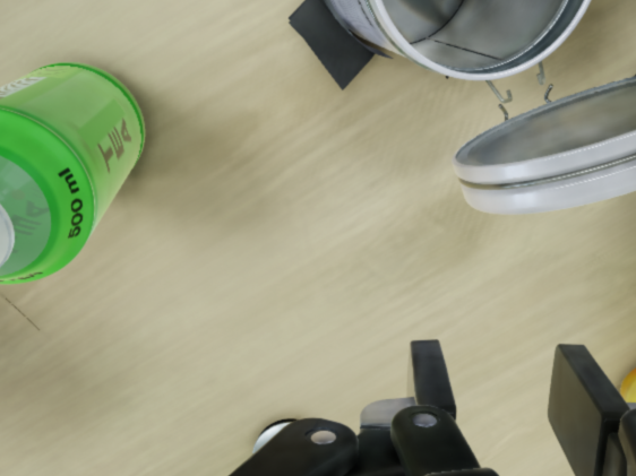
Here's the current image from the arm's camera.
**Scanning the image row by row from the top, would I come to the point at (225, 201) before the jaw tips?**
yes

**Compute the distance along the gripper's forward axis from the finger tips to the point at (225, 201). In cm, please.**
25.8

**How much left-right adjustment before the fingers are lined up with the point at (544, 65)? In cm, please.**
7.7 to the right

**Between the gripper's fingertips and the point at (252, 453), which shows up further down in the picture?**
the point at (252, 453)

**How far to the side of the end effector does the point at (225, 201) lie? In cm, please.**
11.9 to the left

